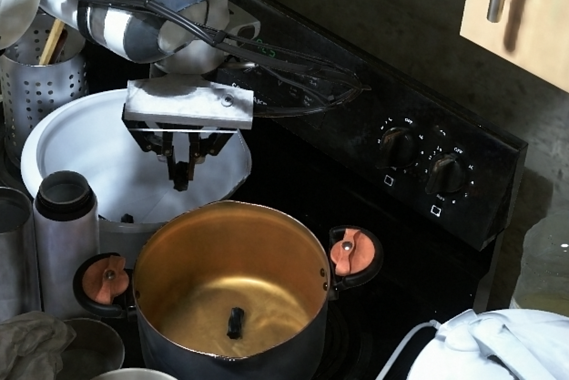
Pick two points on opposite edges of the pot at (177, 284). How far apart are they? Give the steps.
True size ≈ 30.8 cm
Opposite edges: (72, 289), (345, 289)
Size in the image = 345 − 72 = 273 px
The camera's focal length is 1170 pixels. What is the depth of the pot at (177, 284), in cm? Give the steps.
Distance = focal length × true size ÷ size in the image = 1170 × 30.8 ÷ 273 = 132.0 cm
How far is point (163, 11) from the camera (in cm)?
107.3
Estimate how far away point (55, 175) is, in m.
1.33
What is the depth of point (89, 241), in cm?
133.8
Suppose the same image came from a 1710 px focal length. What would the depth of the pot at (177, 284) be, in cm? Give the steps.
Distance = focal length × true size ÷ size in the image = 1710 × 30.8 ÷ 273 = 192.9 cm
